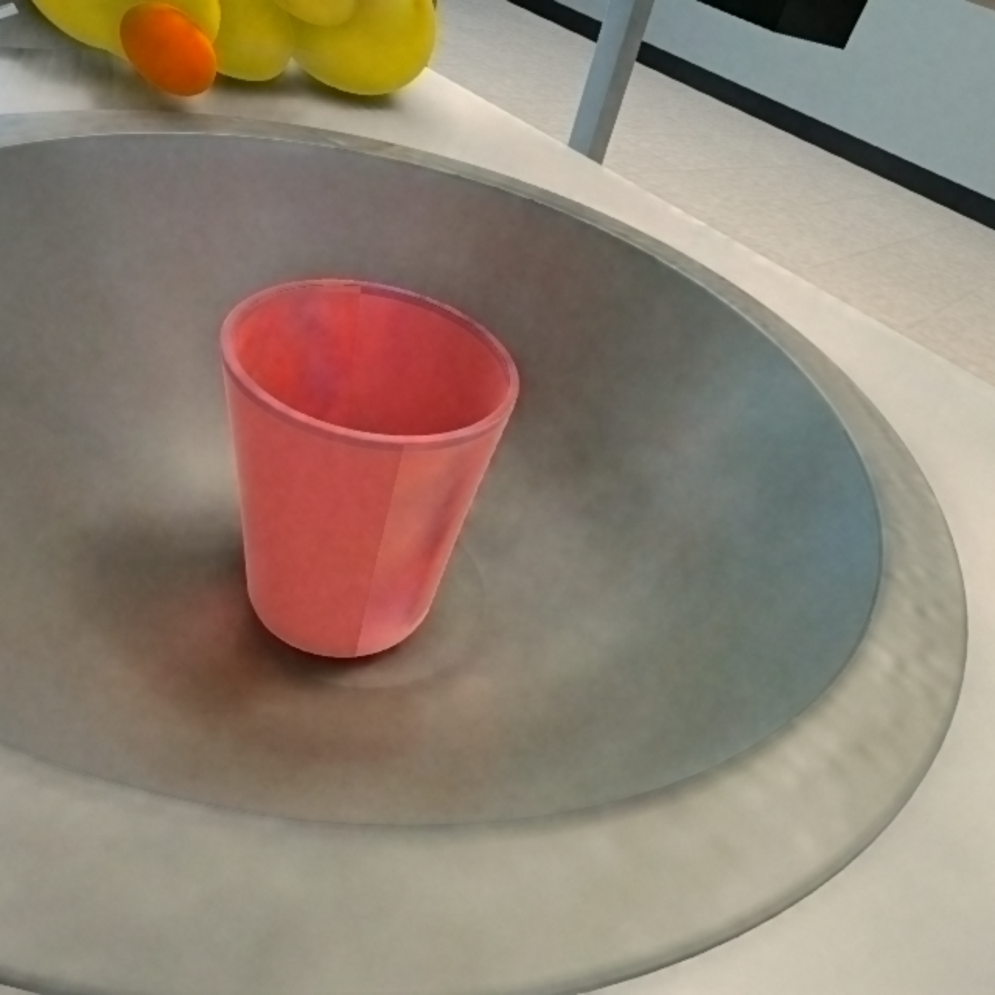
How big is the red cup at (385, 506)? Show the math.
Real span ≈ 6.2 cm
Opposite edges: (359, 281), (401, 640)
Span in the image = sqrt((401 - 359)^2 + (640 - 281)^2) = 361 px
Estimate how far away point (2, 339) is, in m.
0.111
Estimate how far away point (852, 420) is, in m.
0.117
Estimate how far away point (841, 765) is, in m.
0.064
